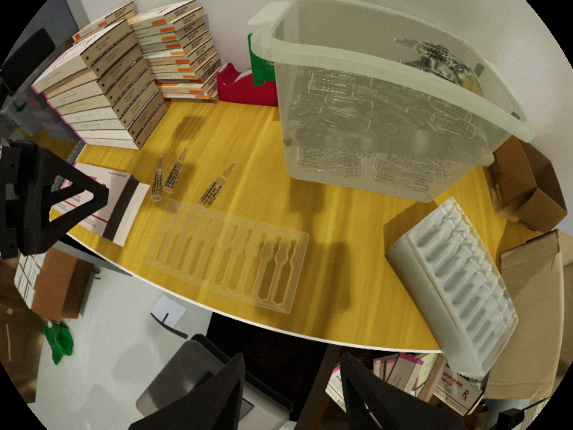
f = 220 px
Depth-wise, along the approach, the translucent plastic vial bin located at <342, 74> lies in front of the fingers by 6.3 centimeters.
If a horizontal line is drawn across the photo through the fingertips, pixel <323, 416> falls below it.
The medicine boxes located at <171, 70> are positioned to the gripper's left.
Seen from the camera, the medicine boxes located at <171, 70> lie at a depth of 29.5 centimeters.
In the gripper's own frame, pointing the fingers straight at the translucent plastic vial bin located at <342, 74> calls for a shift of 3.7 centimeters right and 17.2 centimeters up.
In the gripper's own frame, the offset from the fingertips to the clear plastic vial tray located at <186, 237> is 13.3 centimeters left, 2.0 centimeters up and 16.9 centimeters forward.
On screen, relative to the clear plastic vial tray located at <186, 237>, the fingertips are lower.
